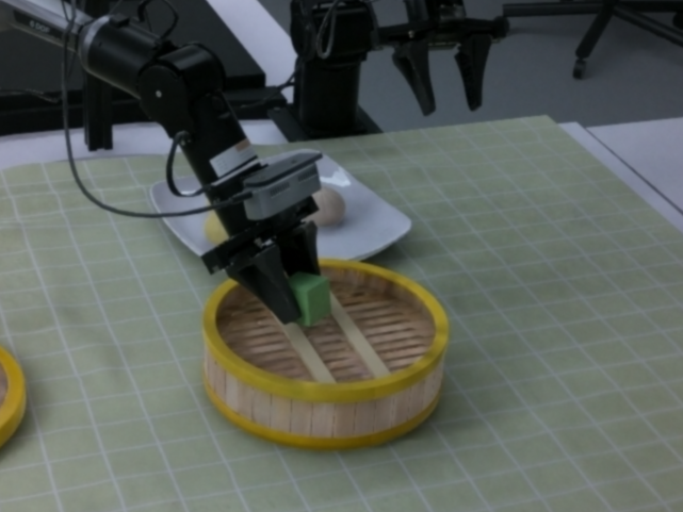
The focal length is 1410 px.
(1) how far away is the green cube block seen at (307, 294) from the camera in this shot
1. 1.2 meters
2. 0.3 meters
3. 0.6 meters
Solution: 1. 1.2 meters
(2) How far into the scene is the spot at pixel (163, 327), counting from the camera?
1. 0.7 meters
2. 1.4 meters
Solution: 2. 1.4 meters
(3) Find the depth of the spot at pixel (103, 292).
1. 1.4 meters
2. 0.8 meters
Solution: 1. 1.4 meters
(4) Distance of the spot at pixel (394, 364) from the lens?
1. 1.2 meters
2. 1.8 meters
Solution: 1. 1.2 meters
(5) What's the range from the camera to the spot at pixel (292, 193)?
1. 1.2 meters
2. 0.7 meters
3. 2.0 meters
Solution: 1. 1.2 meters
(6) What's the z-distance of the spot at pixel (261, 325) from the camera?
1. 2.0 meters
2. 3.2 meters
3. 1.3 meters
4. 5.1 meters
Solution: 3. 1.3 meters
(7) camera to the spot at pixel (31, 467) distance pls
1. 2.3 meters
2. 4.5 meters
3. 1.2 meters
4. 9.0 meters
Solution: 3. 1.2 meters
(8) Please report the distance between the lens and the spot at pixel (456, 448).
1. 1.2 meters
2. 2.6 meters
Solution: 1. 1.2 meters
